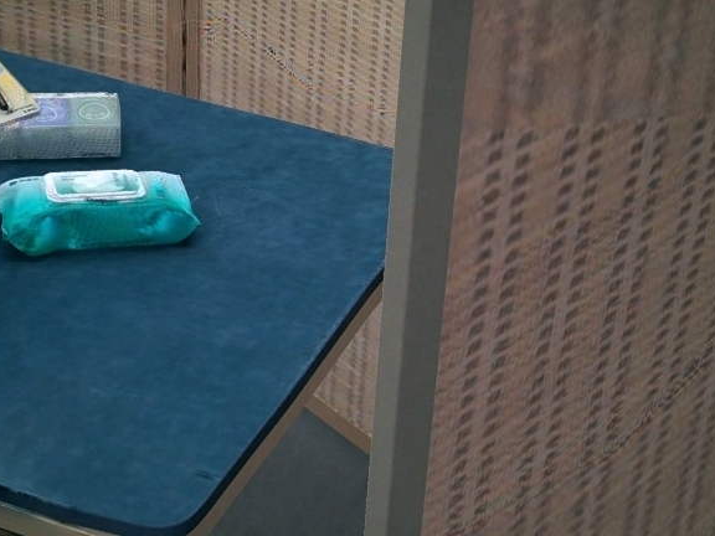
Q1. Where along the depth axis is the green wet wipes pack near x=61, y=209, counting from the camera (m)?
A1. 1.82 metres.

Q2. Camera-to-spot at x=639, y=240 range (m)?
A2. 1.00 metres.

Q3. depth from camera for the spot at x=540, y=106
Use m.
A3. 0.86 metres.

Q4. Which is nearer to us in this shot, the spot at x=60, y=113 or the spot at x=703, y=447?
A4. The spot at x=703, y=447.

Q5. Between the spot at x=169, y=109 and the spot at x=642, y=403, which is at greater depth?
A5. The spot at x=169, y=109.

